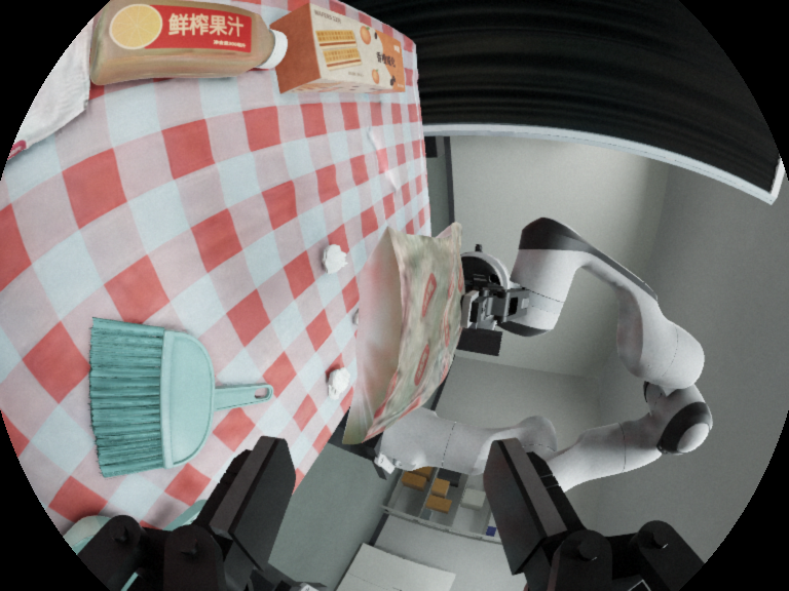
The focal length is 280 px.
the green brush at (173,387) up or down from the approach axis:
down
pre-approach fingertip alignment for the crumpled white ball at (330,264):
left by 2.9 in; up by 1.1 in
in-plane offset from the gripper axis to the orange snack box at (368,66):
left by 1.1 in; up by 10.7 in
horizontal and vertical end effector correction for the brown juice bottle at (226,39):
left by 4.5 in; up by 8.4 in
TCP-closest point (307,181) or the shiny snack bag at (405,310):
the shiny snack bag
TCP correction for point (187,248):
left by 6.1 in; up by 2.5 in
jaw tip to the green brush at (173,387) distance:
7.5 in
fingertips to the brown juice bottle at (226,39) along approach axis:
3.5 in
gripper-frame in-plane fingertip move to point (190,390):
left by 6.4 in; down by 1.9 in
